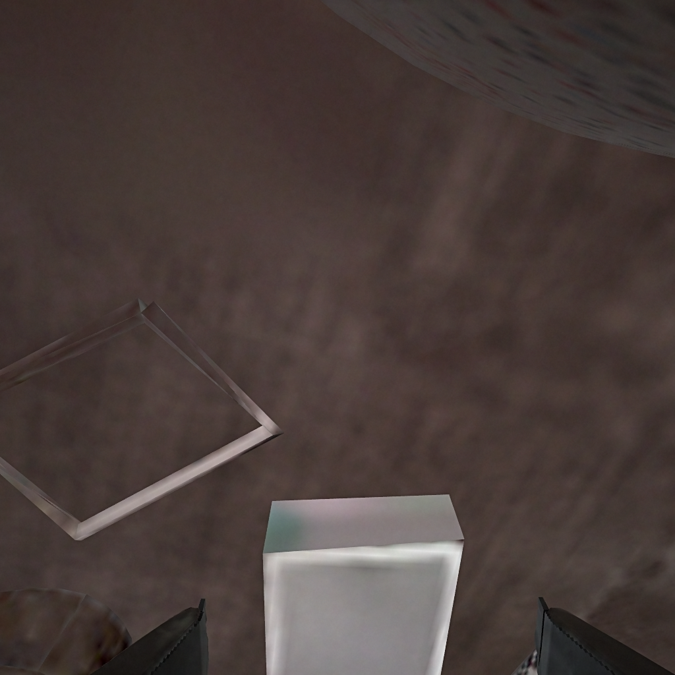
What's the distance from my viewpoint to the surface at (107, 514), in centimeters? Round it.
Roughly 9 centimeters.
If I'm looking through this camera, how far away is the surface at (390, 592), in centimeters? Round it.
That's 9 centimeters.
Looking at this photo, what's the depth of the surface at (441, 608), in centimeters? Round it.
The depth is 9 centimeters.
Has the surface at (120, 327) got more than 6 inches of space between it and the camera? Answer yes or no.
no
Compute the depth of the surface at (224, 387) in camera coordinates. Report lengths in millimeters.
81 millimeters.
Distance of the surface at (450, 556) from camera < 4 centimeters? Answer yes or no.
no
